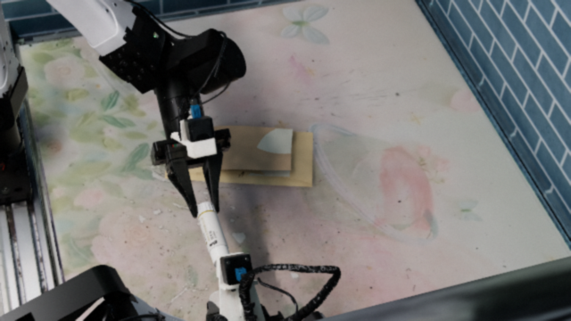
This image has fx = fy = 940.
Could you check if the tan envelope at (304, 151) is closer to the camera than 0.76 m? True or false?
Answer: false
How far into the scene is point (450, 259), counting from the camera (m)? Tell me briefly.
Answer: 1.32 m.
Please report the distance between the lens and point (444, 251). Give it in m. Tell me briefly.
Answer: Looks like 1.33 m.
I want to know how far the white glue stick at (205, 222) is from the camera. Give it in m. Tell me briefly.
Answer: About 1.19 m from the camera.
